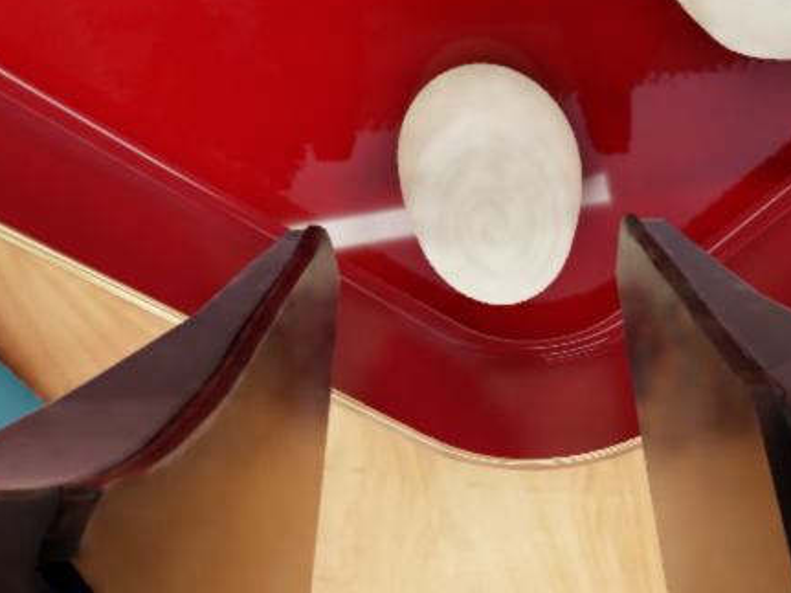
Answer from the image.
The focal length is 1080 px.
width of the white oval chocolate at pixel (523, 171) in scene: 2.6 cm
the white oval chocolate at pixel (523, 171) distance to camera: 15.0 cm
